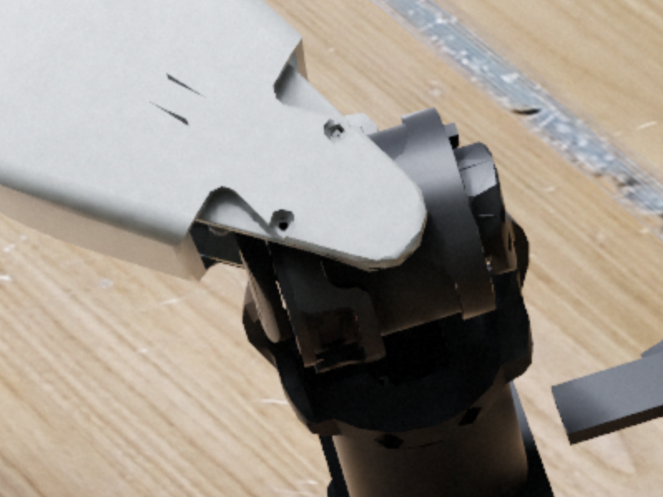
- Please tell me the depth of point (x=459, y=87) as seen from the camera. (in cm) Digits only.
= 143.6
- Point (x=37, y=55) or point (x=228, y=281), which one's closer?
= point (x=37, y=55)
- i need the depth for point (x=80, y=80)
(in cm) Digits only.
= 96.6
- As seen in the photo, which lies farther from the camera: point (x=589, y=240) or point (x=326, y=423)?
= point (x=589, y=240)
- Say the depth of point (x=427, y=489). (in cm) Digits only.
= 105.2
